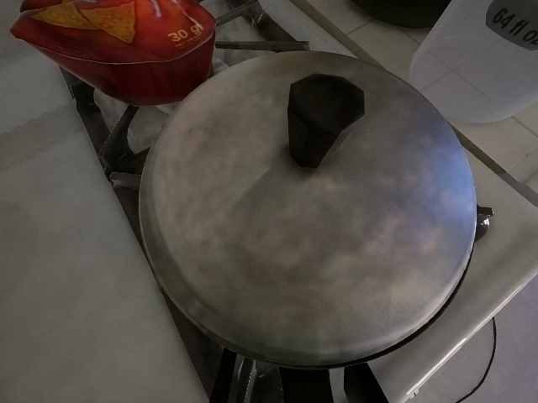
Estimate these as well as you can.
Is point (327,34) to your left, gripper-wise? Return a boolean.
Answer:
False
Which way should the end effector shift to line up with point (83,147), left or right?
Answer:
left
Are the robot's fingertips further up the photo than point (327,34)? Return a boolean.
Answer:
False
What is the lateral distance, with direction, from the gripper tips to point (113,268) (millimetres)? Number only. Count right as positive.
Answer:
-147
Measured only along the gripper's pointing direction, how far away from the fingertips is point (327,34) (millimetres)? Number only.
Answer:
173
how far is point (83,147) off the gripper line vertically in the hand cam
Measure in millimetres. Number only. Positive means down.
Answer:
-131
